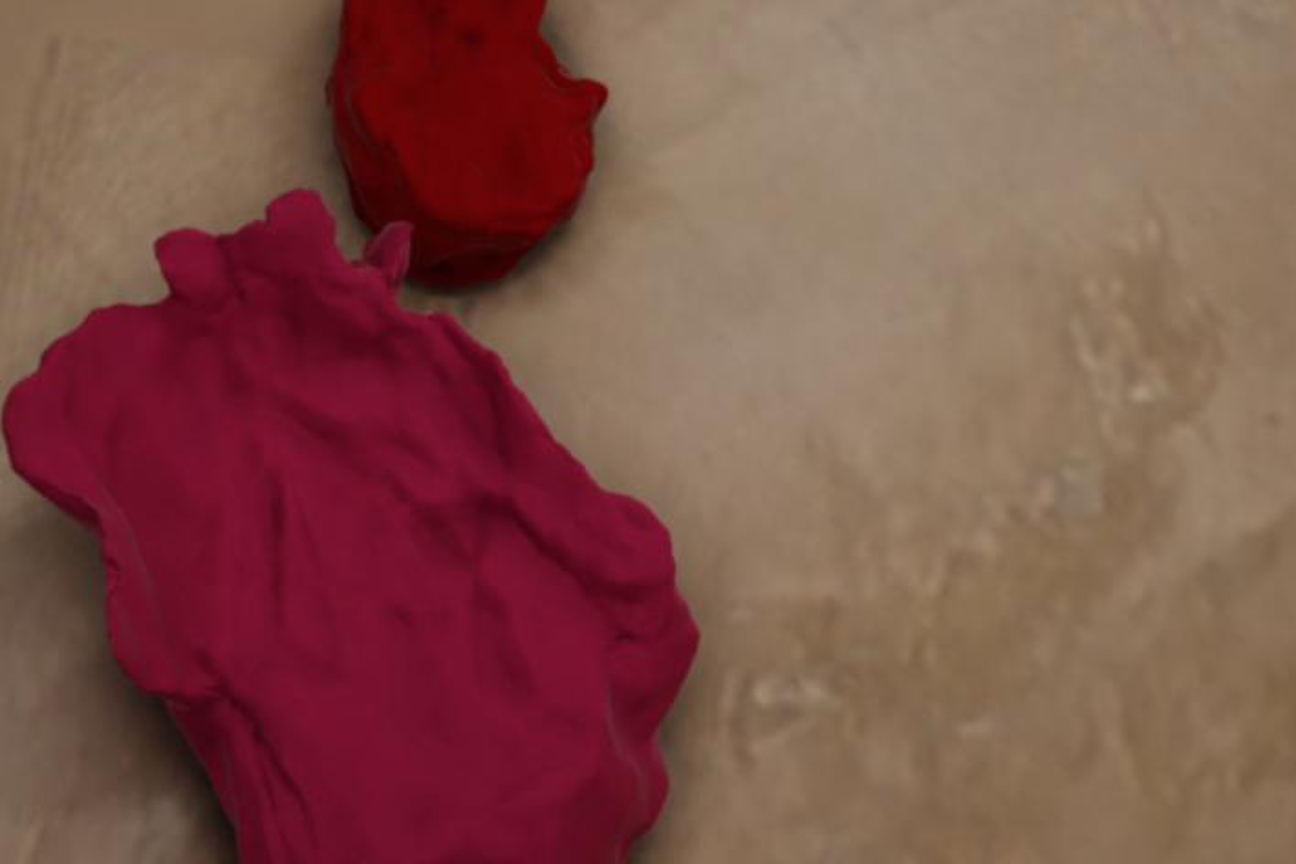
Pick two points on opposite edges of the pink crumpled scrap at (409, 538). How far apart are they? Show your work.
Physical span ≈ 4.5 cm
Opposite edges: (155, 695), (562, 444)
Span in the image = √((562 - 155)² + (695 - 444)²) = 478 px
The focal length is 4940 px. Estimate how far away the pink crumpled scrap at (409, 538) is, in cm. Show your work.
Depth = focal length · physical span / span in the image = 4940 · 4.5 / 478 = 46.5 cm
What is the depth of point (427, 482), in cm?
46.5
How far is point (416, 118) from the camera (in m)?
0.496
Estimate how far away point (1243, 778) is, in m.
0.483
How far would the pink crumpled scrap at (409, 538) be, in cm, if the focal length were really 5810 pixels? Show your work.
Depth = focal length · physical span / span in the image = 5810 · 4.5 / 478 = 54.7 cm
